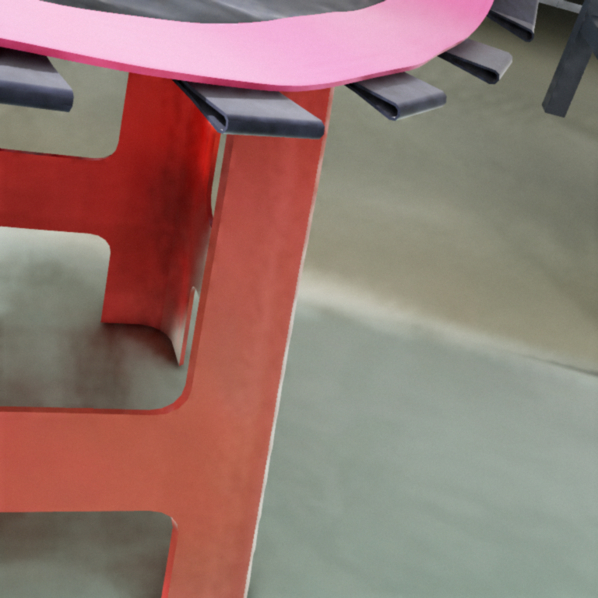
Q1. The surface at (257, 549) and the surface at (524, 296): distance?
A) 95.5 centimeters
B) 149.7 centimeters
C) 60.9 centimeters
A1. C

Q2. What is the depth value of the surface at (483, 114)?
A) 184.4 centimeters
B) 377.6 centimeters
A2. A

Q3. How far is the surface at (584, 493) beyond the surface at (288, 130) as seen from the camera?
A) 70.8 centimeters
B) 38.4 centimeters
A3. A

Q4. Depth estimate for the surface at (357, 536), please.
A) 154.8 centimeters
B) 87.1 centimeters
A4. B

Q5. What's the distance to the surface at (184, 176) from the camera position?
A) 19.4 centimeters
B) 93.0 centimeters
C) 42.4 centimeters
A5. B

